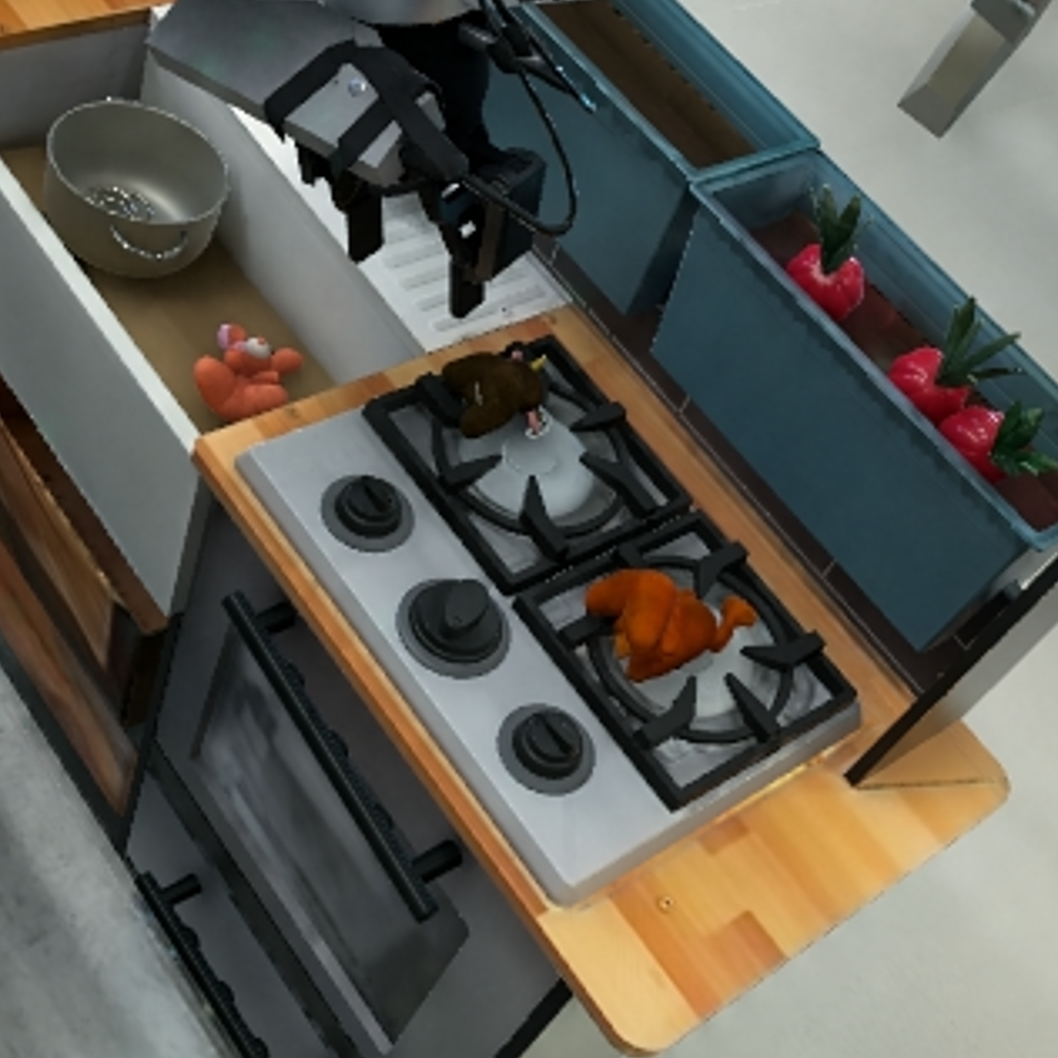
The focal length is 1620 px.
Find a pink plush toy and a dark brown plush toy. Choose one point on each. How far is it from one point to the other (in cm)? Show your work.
Pink plush toy: at (249, 359), depth ≈ 99.4 cm
Dark brown plush toy: at (513, 386), depth ≈ 86.8 cm
Gap across the image ≈ 16.3 cm
Depth gap = 99.4 − 86.8 = 12.6 cm
Straight-line distance = √(gap across the image² + depth gap²) = √(16.3² + 12.6²) = 20.6 cm
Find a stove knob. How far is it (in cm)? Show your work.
Pixel: (363, 510)
Edges: (334, 507), (400, 507)
Span in the image = 400 − 334 = 66 px
True span ≈ 3.4 cm
Distance = focal length × true span / span in the image = 1620 × 3.4 / 66 = 83.5 cm
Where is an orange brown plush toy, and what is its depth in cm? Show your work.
Pixel: (637, 594)
Edges: (652, 569), (692, 660)
Span in the image = √((692 − 652)² + (660 − 569)²) = 99 px
True span ≈ 5.2 cm
Distance = focal length × true span / span in the image = 1620 × 5.2 / 99 = 85.1 cm
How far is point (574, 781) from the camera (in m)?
0.789
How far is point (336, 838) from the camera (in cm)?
96.8
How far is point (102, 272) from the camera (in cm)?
105.0
